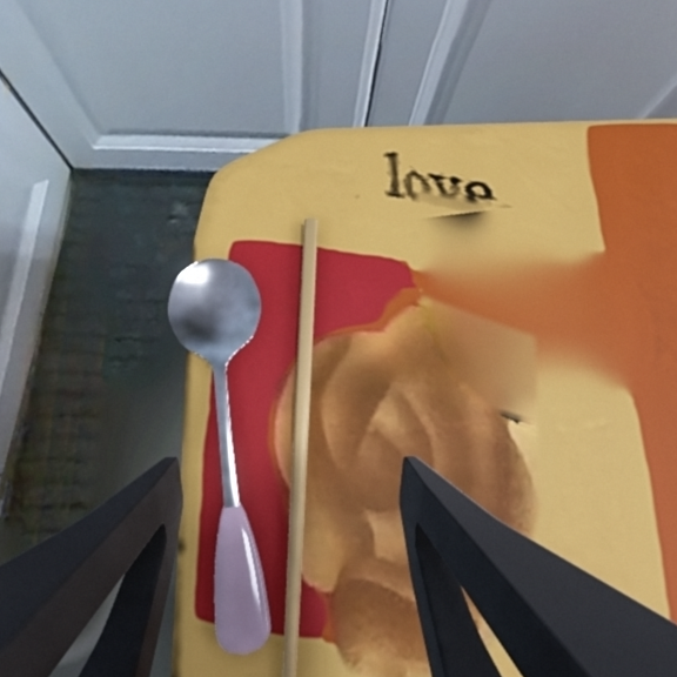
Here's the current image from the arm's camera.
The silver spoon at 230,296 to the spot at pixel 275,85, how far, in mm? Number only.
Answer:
455
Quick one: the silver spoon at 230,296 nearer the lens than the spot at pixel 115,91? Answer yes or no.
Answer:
yes
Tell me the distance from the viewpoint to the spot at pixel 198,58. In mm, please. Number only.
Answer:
522
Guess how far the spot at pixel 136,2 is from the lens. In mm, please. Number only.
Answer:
455
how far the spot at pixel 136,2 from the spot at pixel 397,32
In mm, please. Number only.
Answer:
271
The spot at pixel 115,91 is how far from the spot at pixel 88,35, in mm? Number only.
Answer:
78
